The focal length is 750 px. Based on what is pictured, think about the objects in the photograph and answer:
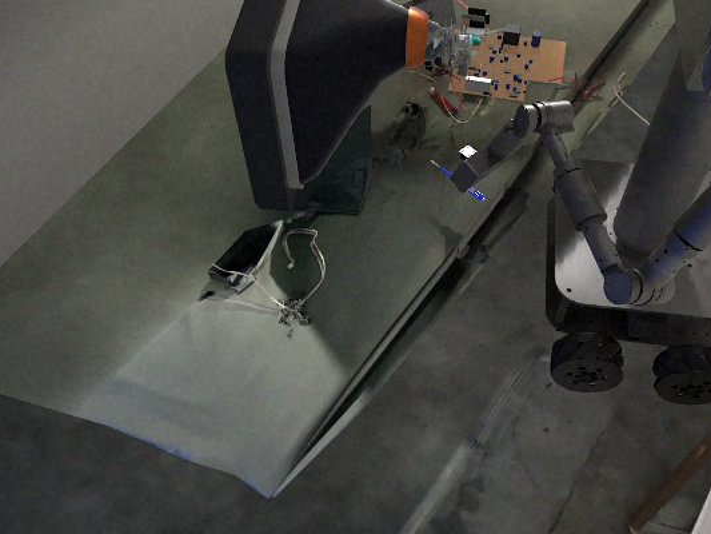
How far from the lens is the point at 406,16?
153.4cm

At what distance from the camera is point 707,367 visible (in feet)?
5.879

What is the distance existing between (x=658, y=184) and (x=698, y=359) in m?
0.456

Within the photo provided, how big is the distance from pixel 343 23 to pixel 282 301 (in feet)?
1.882

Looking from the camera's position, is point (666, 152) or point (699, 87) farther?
point (666, 152)

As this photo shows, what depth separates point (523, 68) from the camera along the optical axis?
199.2cm

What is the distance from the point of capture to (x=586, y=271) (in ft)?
6.070

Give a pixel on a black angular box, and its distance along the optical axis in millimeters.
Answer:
[238, 256], 1621 millimeters

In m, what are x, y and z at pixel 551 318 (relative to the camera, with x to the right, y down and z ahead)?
(0.509, 0.133, 1.934)

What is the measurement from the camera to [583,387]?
194.0 centimetres

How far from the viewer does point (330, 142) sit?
1602mm

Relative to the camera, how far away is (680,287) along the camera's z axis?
1812 millimetres

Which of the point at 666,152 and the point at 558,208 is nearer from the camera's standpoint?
the point at 666,152

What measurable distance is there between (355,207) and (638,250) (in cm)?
72.9

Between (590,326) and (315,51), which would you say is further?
(590,326)

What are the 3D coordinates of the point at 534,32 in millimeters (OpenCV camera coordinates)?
(484, -635, 2023)

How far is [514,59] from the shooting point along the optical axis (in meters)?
2.016

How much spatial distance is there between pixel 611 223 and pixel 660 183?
0.858 ft
